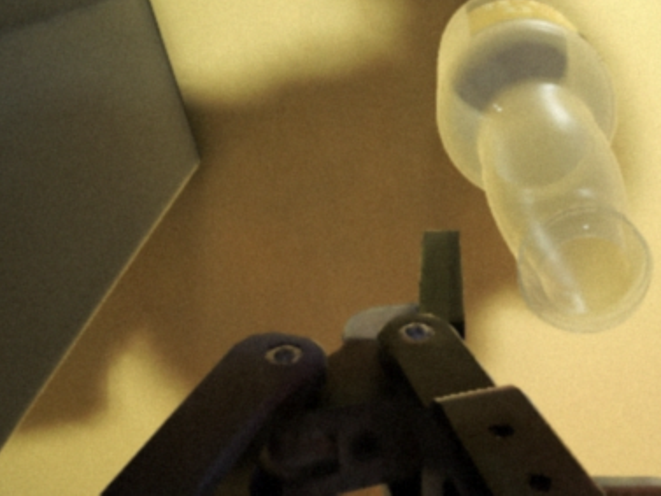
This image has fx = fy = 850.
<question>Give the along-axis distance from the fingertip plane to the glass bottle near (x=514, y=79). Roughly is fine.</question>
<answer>10 cm</answer>
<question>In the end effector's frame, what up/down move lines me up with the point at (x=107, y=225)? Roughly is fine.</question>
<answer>4 cm down</answer>
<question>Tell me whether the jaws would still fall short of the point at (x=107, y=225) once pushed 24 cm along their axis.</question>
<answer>nope</answer>
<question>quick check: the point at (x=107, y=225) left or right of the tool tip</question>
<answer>left</answer>
